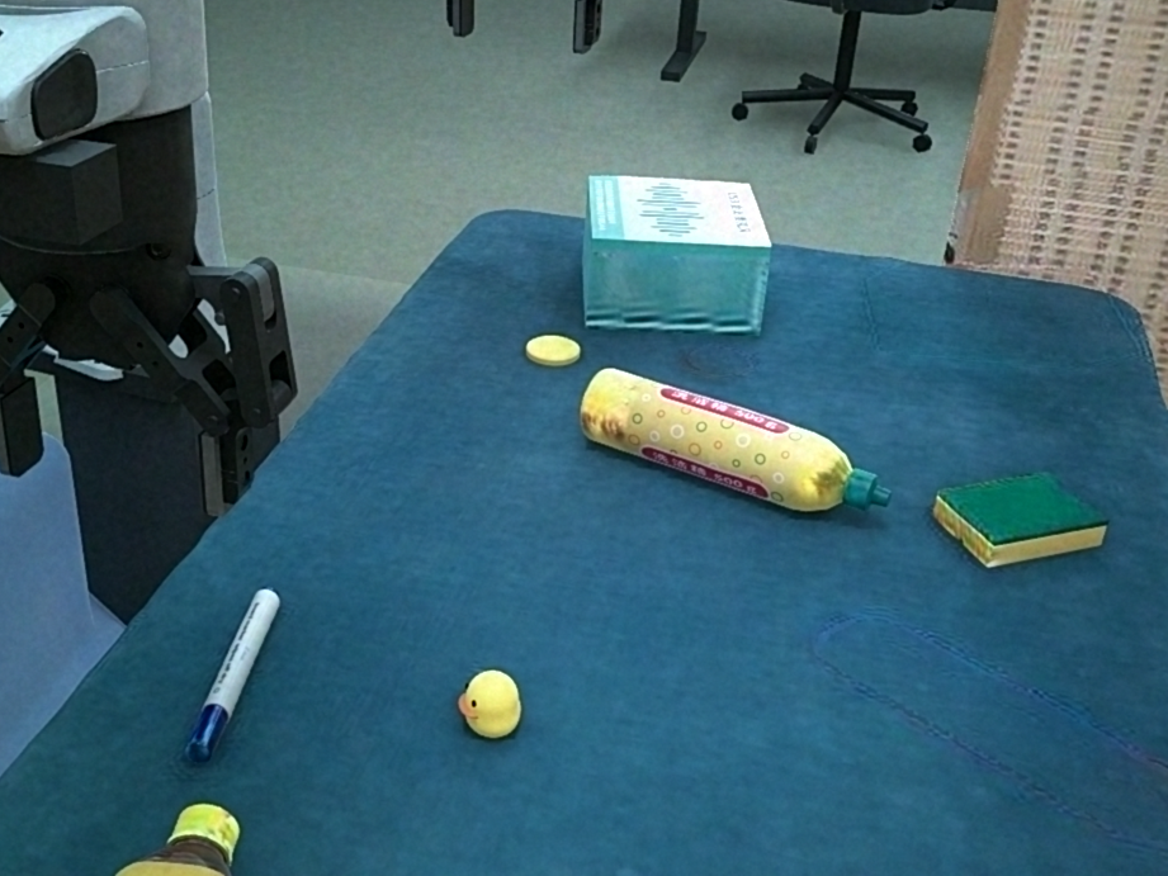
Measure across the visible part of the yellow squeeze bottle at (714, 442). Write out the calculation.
Physical size ~ 5.9 cm
Opposite edges: (702, 477), (728, 404)
Size in the image = sqrt((728 - 702)**2 + (477 - 404)**2) = 77 px
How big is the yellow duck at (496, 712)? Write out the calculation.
Physical size ~ 3.7 cm
Opposite edges: (475, 677), (508, 732)
Size in the image = sqrt((508 - 475)**2 + (732 - 677)**2) = 64 px
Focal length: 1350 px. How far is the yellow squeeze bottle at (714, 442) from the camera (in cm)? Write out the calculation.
Depth = focal length * physical size / size in the image = 1350 * 5.9 / 77 = 103.4 cm
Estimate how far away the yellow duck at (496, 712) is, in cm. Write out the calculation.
Depth = focal length * physical size / size in the image = 1350 * 3.7 / 64 = 78.0 cm
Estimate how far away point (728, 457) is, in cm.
100.3
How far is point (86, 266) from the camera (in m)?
0.496
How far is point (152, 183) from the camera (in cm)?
46.9
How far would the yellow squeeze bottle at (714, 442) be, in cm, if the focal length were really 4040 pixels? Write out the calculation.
Depth = focal length * physical size / size in the image = 4040 * 5.9 / 77 = 309.6 cm
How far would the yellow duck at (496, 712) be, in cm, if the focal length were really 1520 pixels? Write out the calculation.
Depth = focal length * physical size / size in the image = 1520 * 3.7 / 64 = 87.9 cm
